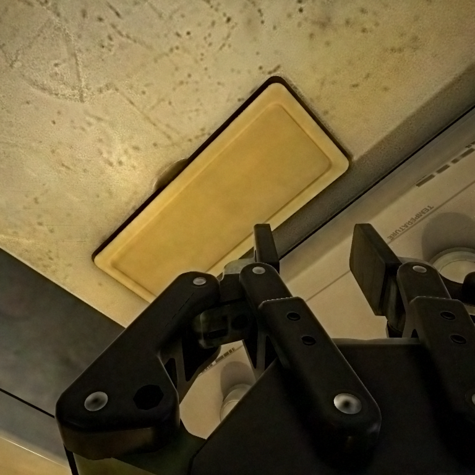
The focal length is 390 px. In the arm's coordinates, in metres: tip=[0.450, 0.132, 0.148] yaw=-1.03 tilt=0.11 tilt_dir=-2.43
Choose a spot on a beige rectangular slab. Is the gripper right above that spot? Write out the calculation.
Beige rectangular slab: at (221, 188)
Going straight down, the gripper lands at: (273, 139)
Offset right in the image ≈ -0.040 m
Offset up in the image ≈ -0.040 m
Image right, in the arm's axes = (cos(yaw), sin(yaw)) = (cos(-1.03), sin(-1.03)) = (0.515, -0.857)
Image up, in the arm's axes = (-sin(yaw), cos(yaw)) = (0.857, 0.515)
Move = offset right × image right + offset up × image up = -0.040 × (0.515, -0.857) + (-0.040) × (0.857, 0.515) = (-0.055, 0.014) m
New position = tip + move = (0.450, 0.132) + (-0.055, 0.014) = (0.395, 0.146) m
Distance to move = √((-0.055)² + 0.014²) = 0.057 m
Lined up (within 0.02 m)? 0.057 ≥ 0.02, so no
